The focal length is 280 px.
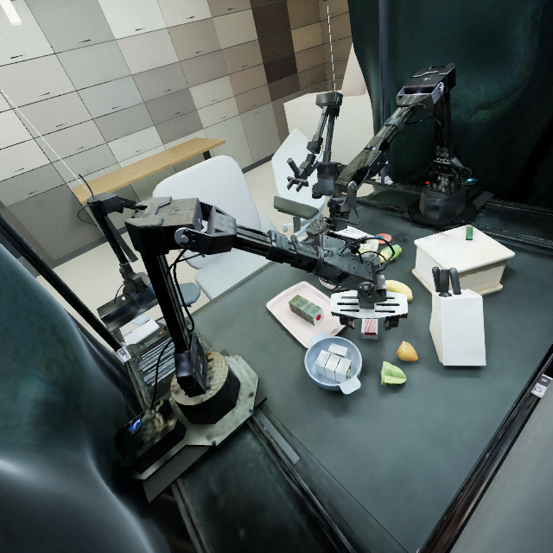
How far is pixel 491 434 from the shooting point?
1.572 feet

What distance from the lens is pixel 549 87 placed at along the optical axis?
0.75m

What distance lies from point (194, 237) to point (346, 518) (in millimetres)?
483

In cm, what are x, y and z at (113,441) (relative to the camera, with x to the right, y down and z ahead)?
(-35.5, 36.1, 61.7)

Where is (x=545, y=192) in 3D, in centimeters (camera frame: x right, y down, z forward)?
(80.6, -25.2, 84.8)

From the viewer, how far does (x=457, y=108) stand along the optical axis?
0.95 meters

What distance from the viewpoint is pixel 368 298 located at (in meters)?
0.51

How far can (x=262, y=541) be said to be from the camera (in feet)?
1.46

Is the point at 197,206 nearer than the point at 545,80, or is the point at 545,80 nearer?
the point at 197,206

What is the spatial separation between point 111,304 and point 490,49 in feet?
4.58

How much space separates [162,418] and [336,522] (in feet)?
1.17

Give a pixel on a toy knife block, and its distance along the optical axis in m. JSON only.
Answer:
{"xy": [454, 334], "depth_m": 0.551}

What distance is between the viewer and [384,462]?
19.05 inches

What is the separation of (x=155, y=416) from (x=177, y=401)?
0.07 metres

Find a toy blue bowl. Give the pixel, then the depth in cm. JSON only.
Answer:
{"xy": [318, 344], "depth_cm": 64.5}

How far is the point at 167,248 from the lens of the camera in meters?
0.35

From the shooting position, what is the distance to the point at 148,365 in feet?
2.57

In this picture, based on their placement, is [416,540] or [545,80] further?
[545,80]

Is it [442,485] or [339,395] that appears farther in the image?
[339,395]
